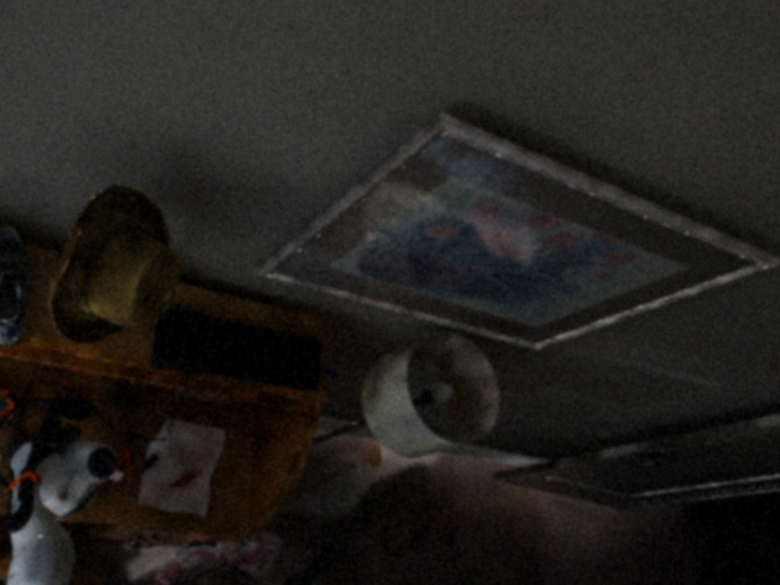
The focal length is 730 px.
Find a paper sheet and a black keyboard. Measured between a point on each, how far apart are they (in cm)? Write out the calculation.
Paper sheet: pixel (178, 462), depth ≈ 212.8 cm
Black keyboard: pixel (238, 349), depth ≈ 181.1 cm
Offset across the image ≈ 37.7 cm
Depth offset = 212.8 - 181.1 = 31.7 cm
Total distance = √(offset across the image² + depth offset²) = √(37.7² + 31.7²) = 49.3 cm
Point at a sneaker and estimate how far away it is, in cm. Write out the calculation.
Position in the image: (4, 263)
Edge pixels: (5, 345), (9, 225)
Size in the image = √((9 - 5)² + (345 - 225)²) = 120 px
Real size ≈ 26.6 cm
Distance from the camera = focal length × real size / size in the image = 730 × 26.6 / 120 = 161.8 cm
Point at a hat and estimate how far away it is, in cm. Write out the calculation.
Position in the image: (106, 247)
Edge pixels: (82, 344), (153, 202)
Size in the image = √((153 - 82)² + (344 - 202)²) = 159 px
Real size ≈ 31.0 cm
Distance from the camera = focal length × real size / size in the image = 730 × 31.0 / 159 = 142.3 cm
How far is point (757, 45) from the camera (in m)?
1.056
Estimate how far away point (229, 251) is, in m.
1.733
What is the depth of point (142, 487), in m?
2.054
